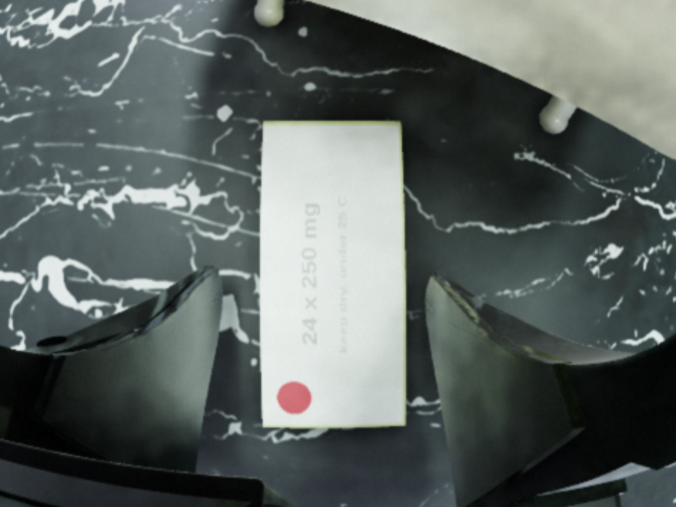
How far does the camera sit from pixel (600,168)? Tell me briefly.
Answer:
17.6 cm or so.
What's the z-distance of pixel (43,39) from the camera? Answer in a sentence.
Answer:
It's about 17.6 cm away.
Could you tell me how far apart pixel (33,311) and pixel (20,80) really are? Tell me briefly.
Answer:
approx 11.1 cm
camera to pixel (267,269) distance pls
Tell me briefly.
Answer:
Depth: 15.0 cm.
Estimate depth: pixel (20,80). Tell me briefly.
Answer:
Roughly 17.5 cm from the viewpoint.
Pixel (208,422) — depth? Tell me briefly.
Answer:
About 16.6 cm from the camera.
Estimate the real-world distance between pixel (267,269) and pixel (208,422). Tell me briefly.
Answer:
6.9 cm
